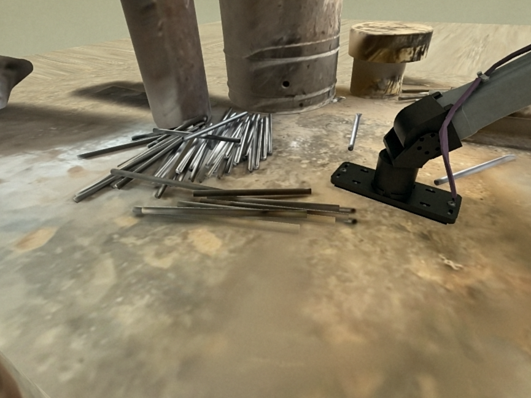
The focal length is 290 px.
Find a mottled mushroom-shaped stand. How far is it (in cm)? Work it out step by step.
Pixel: (372, 67)
Edges: (390, 21), (390, 98)
Size in pixels = 98 − 21 = 77 px
True size ≈ 23.2 cm
Distance = focal length × true size / size in pixels = 290 × 23.2 / 77 = 87.4 cm
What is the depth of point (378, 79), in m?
0.84
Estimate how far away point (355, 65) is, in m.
0.88
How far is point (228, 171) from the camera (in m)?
0.56
